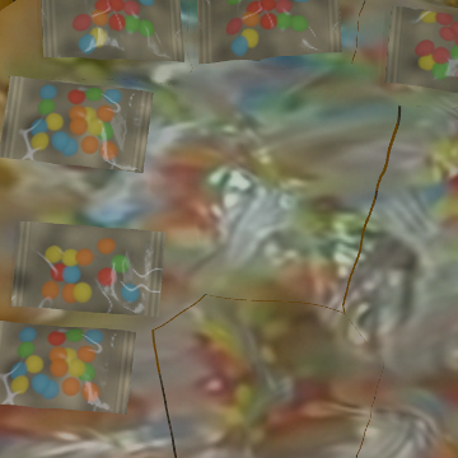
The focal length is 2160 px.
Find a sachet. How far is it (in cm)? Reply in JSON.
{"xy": [45, 373], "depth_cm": 45.9}
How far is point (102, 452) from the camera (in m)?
0.456
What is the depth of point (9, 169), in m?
0.479
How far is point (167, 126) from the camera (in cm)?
48.0
